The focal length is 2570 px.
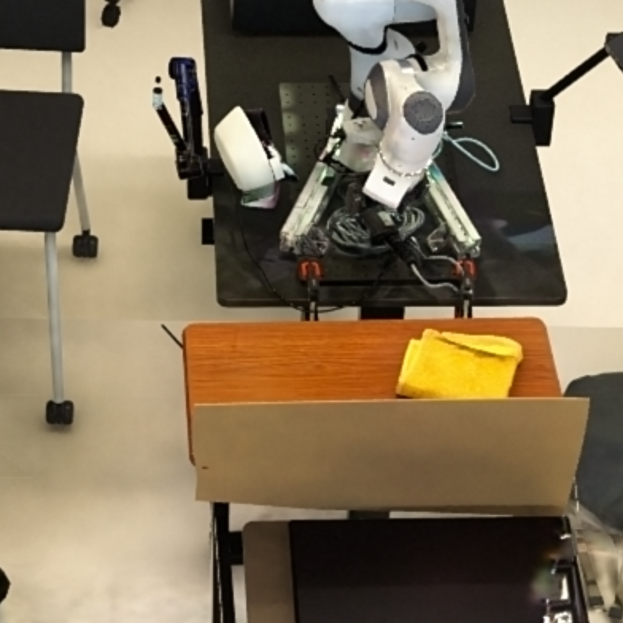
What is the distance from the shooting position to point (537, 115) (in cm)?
477.4

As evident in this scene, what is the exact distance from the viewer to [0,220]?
16.142ft

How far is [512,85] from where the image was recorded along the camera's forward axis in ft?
16.05

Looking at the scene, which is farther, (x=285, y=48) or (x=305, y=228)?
(x=285, y=48)

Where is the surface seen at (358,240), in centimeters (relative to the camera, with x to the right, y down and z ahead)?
(8.1, -12.2, 444.5)

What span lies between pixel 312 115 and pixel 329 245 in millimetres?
401

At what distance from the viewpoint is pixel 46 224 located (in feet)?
16.15

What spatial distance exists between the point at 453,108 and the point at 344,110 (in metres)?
0.33

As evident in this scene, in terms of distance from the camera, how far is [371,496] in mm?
4020

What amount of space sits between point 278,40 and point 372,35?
2.130ft

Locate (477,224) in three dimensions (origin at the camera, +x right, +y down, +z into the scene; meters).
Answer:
(0.293, -0.153, 4.535)

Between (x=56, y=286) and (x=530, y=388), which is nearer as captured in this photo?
(x=530, y=388)

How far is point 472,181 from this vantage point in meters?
4.64

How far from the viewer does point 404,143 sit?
4.16m

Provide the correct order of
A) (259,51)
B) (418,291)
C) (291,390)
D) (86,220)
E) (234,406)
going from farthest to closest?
(86,220)
(259,51)
(418,291)
(291,390)
(234,406)

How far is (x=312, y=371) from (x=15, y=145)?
3.976 feet

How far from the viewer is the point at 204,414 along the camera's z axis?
383.0 centimetres
